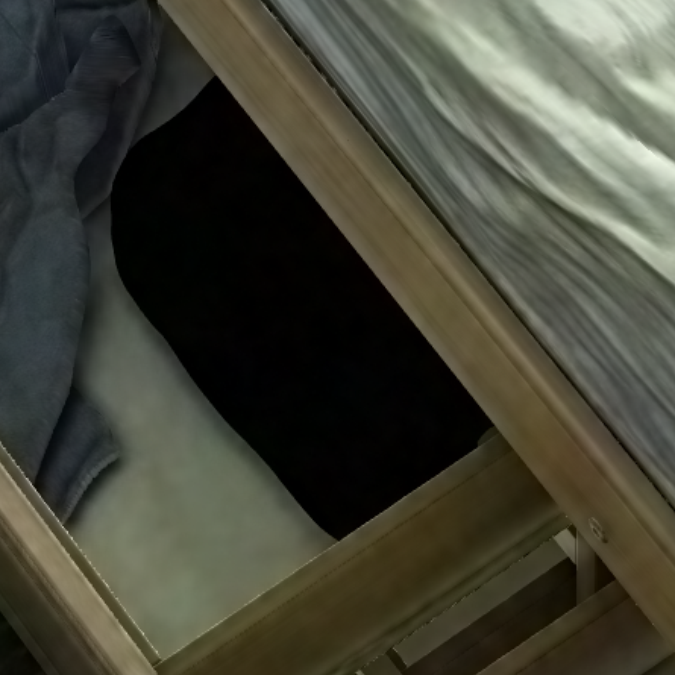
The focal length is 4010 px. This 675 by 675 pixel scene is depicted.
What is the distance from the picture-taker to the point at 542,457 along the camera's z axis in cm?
212.9

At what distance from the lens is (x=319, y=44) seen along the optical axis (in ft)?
6.95

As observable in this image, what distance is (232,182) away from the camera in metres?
2.49

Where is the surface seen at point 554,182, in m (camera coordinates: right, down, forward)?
(0.102, -0.073, 1.891)

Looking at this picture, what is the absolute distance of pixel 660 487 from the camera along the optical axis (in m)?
2.04

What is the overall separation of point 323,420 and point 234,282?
11.2 cm

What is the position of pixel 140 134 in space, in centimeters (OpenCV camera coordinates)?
(-12.7, -13.1, 258.4)

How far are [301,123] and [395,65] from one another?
7.54 inches

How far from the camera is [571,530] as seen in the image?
2479 mm

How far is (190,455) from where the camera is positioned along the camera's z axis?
8.139 feet

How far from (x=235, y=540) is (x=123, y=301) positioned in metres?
0.18

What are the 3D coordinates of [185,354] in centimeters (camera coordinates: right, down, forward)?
(-9.4, 1.0, 248.0)

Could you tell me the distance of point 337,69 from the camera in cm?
210.9

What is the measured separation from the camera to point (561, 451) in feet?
6.85

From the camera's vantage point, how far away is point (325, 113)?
2148 mm
